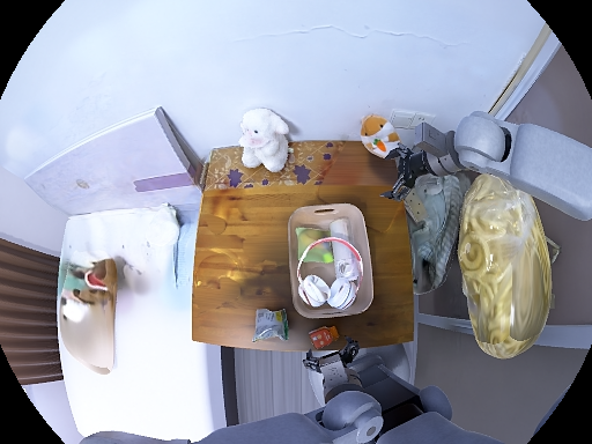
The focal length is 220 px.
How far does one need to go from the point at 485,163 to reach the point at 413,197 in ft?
1.809

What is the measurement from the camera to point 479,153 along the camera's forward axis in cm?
24.0

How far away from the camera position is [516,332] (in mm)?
281

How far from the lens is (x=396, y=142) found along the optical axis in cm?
66.5

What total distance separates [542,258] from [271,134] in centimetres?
86.9

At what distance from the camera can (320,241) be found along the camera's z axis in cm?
58.3

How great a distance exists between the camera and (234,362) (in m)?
1.224

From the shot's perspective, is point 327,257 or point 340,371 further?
point 327,257

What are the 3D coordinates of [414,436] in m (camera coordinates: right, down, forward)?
(0.235, 0.425, 0.241)

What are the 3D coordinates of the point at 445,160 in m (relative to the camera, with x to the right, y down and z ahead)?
(0.260, -0.108, 0.312)

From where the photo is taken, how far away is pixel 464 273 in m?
0.496

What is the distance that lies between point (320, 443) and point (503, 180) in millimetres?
755

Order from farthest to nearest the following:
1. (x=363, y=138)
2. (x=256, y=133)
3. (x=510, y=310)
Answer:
(x=363, y=138), (x=256, y=133), (x=510, y=310)

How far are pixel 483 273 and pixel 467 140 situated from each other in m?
0.387

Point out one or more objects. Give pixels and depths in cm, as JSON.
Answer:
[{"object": "orange square bottle", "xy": [324, 339], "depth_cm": 56.7}, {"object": "orange plush hamster", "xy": [382, 143], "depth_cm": 66.6}, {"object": "white thermos bottle", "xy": [348, 266], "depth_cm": 59.6}, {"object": "white plush lamb", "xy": [266, 146], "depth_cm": 67.7}, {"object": "flat beige rectangle", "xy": [420, 208], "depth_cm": 75.4}]

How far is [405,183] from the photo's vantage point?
0.429 m

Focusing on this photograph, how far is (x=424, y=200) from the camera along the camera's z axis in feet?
2.496

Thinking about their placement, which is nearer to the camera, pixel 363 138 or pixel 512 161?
pixel 512 161
